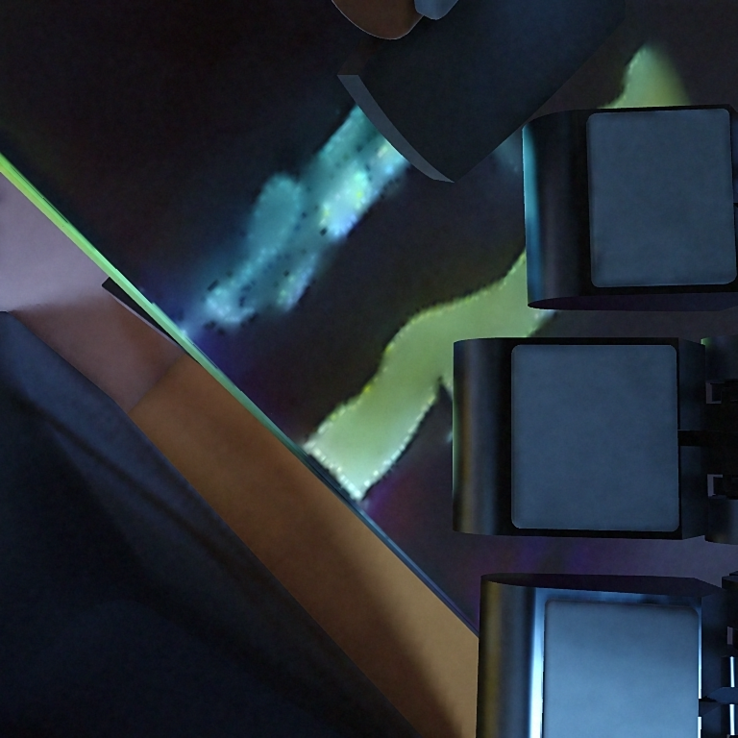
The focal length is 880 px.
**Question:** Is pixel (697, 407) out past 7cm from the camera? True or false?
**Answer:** true

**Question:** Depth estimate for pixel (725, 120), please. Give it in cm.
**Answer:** approx. 13.1cm

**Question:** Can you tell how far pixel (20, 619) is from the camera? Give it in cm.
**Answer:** approx. 27.4cm

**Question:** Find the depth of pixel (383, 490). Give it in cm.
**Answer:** approx. 19.6cm

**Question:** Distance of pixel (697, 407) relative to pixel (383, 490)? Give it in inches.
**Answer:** approx. 3.2in

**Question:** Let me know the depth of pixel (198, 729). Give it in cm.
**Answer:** approx. 29.6cm

